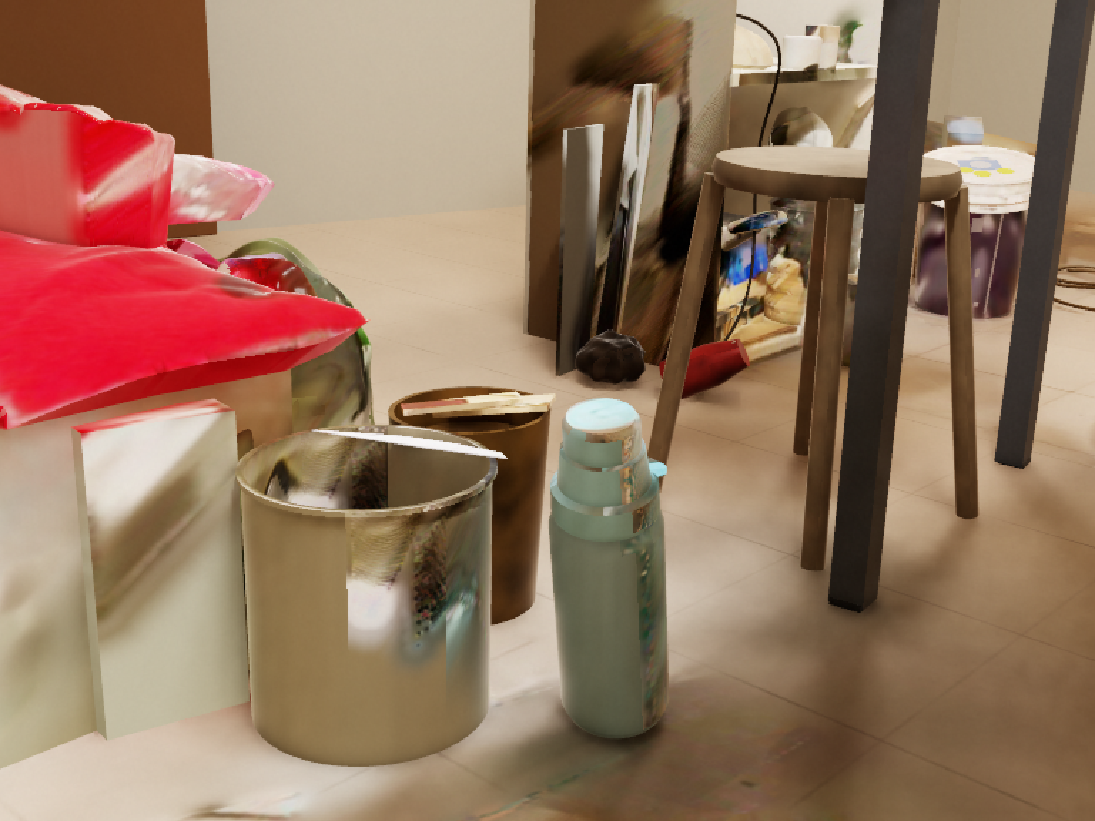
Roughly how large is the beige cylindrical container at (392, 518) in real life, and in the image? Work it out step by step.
Real span ≈ 31.3 cm
Edge pixels: (371, 424), (371, 766)
Span in the image = 766 - 424 = 342 px
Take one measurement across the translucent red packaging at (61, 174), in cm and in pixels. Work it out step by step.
Real span ≈ 13.1 cm
Edge pixels: (45, 240), (78, 105)
Span in the image = sqrt((78 - 45)^2 + (240 - 105)^2) = 139 px
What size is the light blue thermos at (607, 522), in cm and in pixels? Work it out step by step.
Real span ≈ 31.5 cm
Edge pixels: (607, 397), (609, 738)
Span in the image = sqrt((609 - 607)^2 + (738 - 397)^2) = 341 px
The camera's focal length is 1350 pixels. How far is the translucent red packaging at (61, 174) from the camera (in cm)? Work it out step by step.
Depth = focal length * real span / span in the image = 1350 * 13.1 / 139 = 127.2 cm
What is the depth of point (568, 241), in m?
2.29
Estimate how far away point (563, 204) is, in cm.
226.9
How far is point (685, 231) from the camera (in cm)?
234.8
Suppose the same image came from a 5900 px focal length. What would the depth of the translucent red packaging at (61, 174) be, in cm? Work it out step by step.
Depth = focal length * real span / span in the image = 5900 * 13.1 / 139 = 556.0 cm
